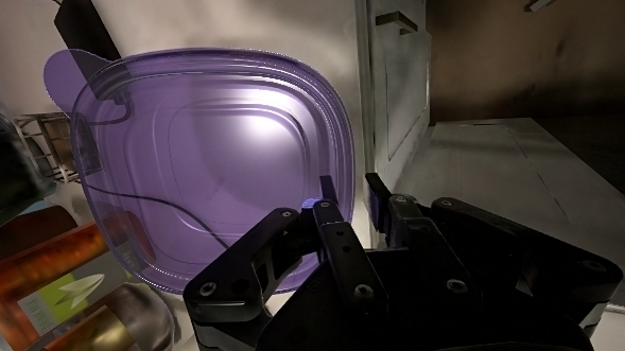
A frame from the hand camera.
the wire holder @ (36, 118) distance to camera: 391 mm.
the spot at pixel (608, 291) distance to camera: 78 mm.
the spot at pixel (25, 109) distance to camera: 554 mm.
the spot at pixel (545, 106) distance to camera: 877 mm.
